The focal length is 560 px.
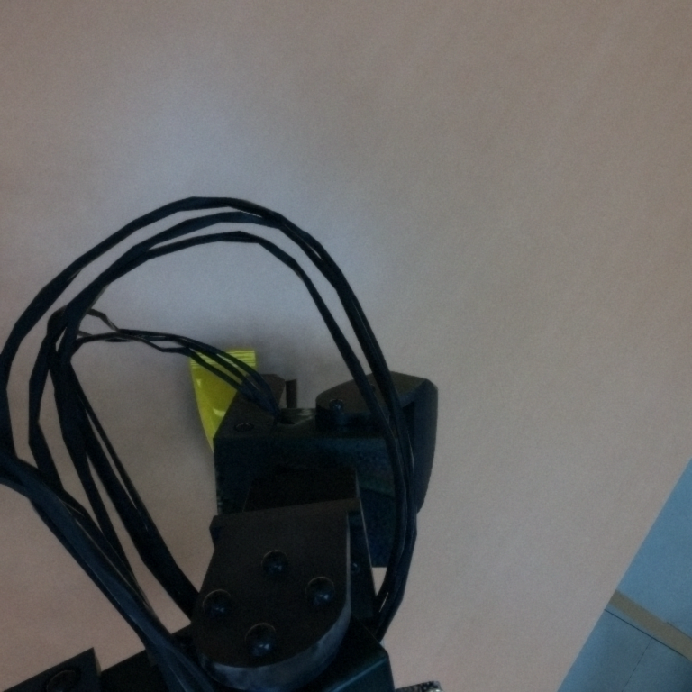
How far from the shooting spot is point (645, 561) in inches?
67.15

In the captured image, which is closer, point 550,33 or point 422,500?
point 422,500

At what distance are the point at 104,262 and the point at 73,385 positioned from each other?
79mm

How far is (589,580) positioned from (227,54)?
0.936ft

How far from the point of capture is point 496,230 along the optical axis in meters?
0.205

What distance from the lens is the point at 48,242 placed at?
139 millimetres

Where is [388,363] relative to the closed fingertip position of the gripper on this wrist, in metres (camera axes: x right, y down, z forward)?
(0.015, -0.007, 0.017)

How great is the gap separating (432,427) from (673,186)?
0.608 feet

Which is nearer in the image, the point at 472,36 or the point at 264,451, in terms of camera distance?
the point at 264,451

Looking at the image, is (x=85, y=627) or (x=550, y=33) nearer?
(x=85, y=627)

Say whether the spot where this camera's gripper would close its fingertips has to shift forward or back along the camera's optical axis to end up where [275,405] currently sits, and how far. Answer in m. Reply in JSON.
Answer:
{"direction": "back", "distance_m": 0.064}

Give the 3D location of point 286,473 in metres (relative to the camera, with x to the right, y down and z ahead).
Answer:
(-0.012, 0.025, 0.110)

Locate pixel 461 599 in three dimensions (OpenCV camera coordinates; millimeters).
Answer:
(50, 109, 240)

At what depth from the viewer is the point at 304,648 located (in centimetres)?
5.7

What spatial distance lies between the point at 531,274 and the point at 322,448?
143 mm

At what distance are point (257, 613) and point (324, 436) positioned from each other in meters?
0.049

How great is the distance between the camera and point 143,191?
0.146m

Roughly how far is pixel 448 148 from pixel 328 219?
5.1 centimetres

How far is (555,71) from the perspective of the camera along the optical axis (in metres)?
0.202

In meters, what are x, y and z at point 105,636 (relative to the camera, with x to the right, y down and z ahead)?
(-0.072, 0.088, 0.168)

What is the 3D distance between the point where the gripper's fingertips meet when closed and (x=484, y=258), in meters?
0.074

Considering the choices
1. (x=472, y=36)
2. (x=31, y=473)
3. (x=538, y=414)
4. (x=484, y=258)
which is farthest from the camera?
(x=538, y=414)

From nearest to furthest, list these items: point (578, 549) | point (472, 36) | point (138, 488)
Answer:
point (138, 488), point (472, 36), point (578, 549)

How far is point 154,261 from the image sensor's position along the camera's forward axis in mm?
151

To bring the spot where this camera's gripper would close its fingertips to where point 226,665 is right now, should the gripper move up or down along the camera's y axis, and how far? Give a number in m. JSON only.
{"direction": "down", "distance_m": 0.019}

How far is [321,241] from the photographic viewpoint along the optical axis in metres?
0.173

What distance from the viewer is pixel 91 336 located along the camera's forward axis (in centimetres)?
8.6
